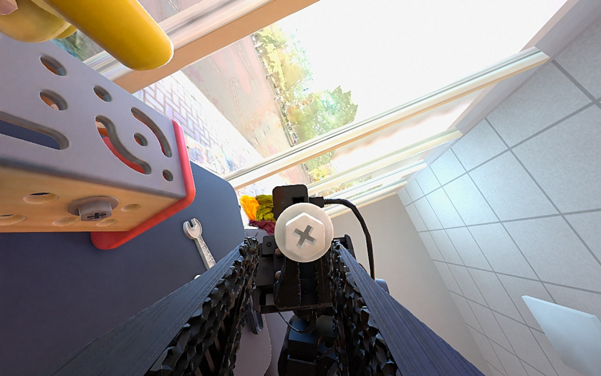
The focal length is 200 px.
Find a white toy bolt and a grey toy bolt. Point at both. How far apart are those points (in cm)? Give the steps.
White toy bolt: pixel (301, 220), depth ~ 10.2 cm
Grey toy bolt: pixel (85, 207), depth ~ 17.6 cm
Offset across the image ~ 19.4 cm
Depth offset = 17.6 - 10.2 = 7.4 cm
Straight-line distance = sqrt(offset across the image**2 + depth offset**2) = sqrt(19.4**2 + 7.4**2) = 20.8 cm
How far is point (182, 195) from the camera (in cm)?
25.2
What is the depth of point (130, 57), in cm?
6.6
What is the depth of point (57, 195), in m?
0.16
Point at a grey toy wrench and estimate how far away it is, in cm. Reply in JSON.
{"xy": [196, 231], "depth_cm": 47.2}
